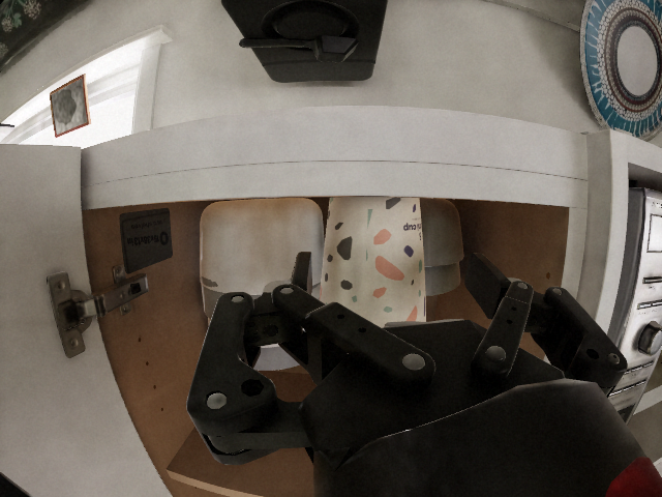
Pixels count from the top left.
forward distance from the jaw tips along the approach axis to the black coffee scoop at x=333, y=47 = 21.8 cm.
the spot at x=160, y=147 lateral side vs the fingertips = Left.
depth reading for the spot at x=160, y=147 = 15.9 cm.
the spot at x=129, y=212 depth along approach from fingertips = 7.9 cm.
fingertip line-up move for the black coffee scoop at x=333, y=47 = 2.9 cm to the left; 18.0 cm up.
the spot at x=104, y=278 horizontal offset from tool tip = 23.2 cm to the left.
